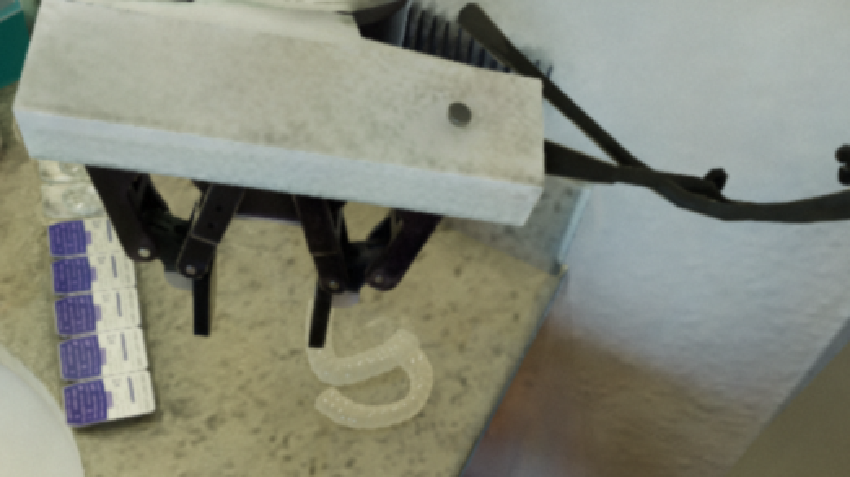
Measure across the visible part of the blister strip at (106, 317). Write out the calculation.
Actual size ≈ 4.5 cm
Edge pixels: (55, 326), (139, 313)
Size in the image = √((139 - 55)² + (326 - 313)²) = 85 px
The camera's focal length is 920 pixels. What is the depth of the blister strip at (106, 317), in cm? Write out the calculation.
Depth = focal length × actual size / size in the image = 920 × 4.5 / 85 = 48.7 cm
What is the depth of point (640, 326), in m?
0.635
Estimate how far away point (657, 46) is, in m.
0.495
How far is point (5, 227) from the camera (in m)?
0.551
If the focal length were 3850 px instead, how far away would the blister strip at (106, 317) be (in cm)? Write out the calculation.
Depth = focal length × actual size / size in the image = 3850 × 4.5 / 85 = 203.8 cm
